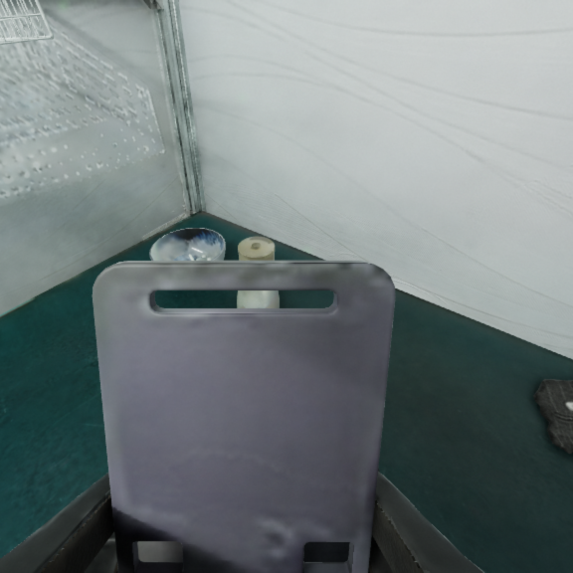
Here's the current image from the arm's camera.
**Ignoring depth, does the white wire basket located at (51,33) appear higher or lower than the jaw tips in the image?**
higher

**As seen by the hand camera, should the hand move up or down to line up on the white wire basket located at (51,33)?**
up

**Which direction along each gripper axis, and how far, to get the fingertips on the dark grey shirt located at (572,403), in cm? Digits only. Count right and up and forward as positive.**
(33.7, -16.4, 24.1)

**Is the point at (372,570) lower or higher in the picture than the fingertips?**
lower

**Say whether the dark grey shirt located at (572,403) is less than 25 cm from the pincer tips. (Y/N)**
N

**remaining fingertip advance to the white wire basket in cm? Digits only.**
31.9

